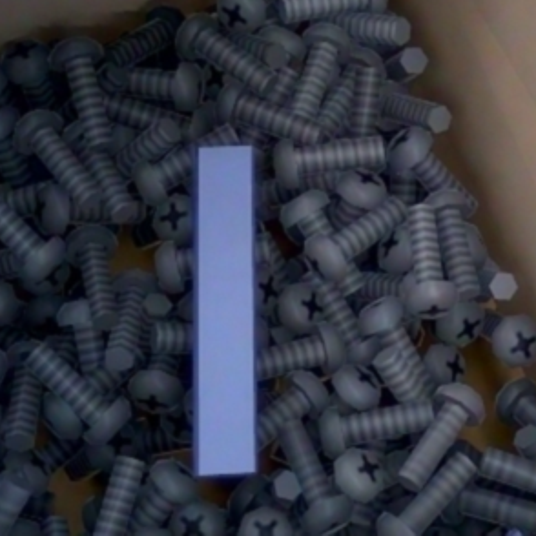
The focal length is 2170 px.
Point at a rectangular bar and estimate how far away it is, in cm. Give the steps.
Pixel: (219, 383)
Endpoints: (225, 145), (225, 477)
Size in pixels = 477 - 145 = 332 px
Physical size ≈ 5.1 cm
Depth = focal length · physical size / size in pixels = 2170 · 5.1 / 332 = 33.3 cm
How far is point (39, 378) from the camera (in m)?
0.327
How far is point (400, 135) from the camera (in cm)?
35.0
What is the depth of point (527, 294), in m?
0.349
